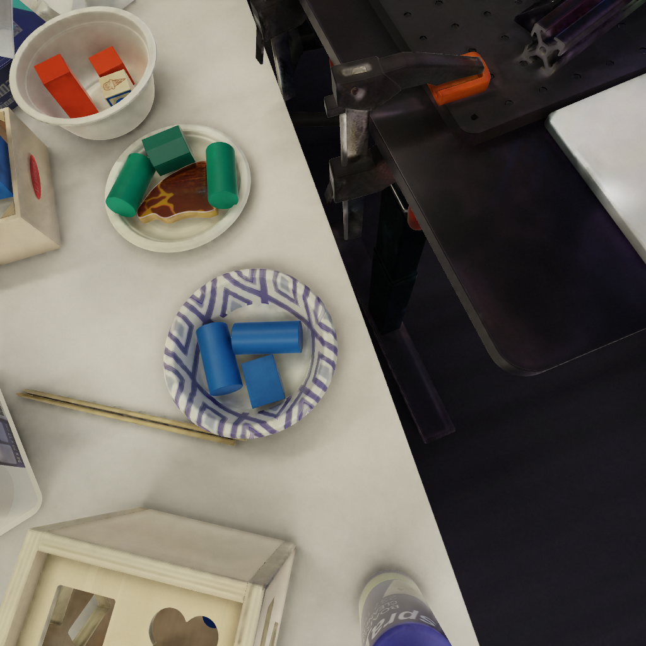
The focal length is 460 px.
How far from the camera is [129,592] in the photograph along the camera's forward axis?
25.5 centimetres

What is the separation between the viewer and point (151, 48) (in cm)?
46.8

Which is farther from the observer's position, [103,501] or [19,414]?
[19,414]

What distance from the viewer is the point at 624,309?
269 mm

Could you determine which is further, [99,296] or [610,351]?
[610,351]

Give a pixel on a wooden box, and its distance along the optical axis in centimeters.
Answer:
(28,161), 46.1 centimeters

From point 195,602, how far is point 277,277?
0.829ft

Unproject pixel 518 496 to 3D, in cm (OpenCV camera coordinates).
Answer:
(45.6, 40.5, 106.6)

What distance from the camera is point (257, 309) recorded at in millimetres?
437

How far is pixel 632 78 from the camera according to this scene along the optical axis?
31.3 centimetres

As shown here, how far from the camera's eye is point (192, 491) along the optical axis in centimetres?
39.4

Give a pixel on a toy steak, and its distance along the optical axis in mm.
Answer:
(170, 207), 462 mm

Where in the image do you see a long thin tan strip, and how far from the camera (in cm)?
(168,422), 40.8 cm

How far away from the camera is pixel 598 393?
44.26 inches

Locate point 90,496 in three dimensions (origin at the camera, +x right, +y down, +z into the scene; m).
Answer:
(-0.203, 0.152, 0.398)

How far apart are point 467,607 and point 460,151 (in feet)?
3.422

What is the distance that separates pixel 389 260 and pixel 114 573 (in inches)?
23.91

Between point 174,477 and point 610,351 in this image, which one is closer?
point 174,477

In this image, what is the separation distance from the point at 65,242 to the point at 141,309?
118mm

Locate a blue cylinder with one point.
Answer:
(267, 333)

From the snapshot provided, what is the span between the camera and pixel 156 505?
1.288ft

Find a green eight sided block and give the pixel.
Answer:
[159, 147]
